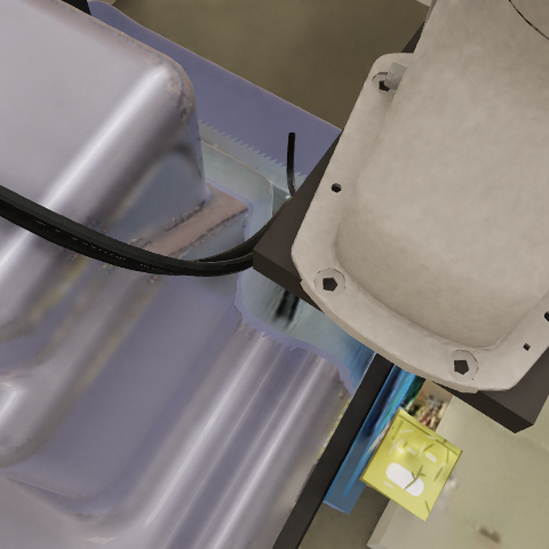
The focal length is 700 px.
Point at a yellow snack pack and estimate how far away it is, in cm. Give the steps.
Location: (398, 476)
Edge pixels: (392, 499), (431, 430)
Apparent size = √((431 - 392)² + (499 - 430)²) = 79 px
True size ≈ 10.0 cm
Depth = focal length × true size / apparent size = 700 × 10.0 / 79 = 88.6 cm
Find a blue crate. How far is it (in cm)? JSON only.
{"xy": [339, 495], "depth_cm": 86.6}
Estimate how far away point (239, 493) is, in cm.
67.1
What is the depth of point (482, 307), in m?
0.326
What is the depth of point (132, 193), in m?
0.409
